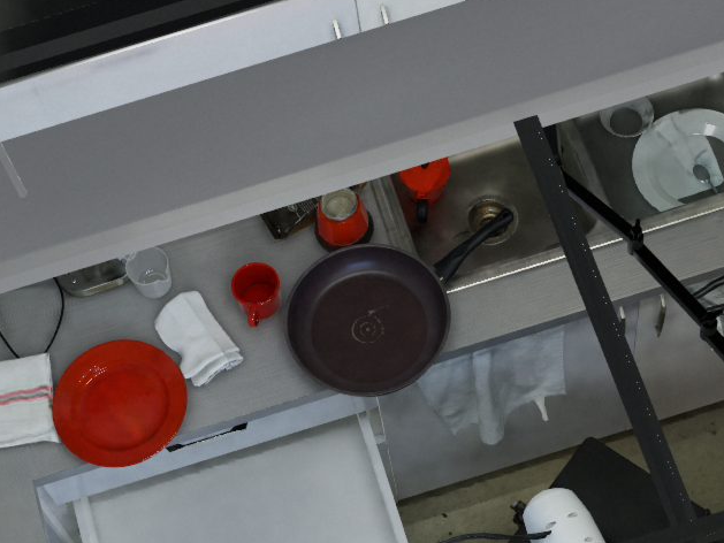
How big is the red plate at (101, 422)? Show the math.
Physical size ~ 25.9 cm
Edge pixels: (52, 403), (187, 403)
Size in the image = 187 - 52 = 135 px
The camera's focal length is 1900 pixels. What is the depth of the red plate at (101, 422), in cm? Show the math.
Distance = focal length * physical size / size in the image = 1900 * 25.9 / 135 = 364.5 cm
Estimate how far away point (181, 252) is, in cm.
371.3
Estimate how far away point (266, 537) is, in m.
3.848
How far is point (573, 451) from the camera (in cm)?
443.9
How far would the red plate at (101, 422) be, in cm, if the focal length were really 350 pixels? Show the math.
Distance = focal length * physical size / size in the image = 350 * 25.9 / 135 = 67.1 cm
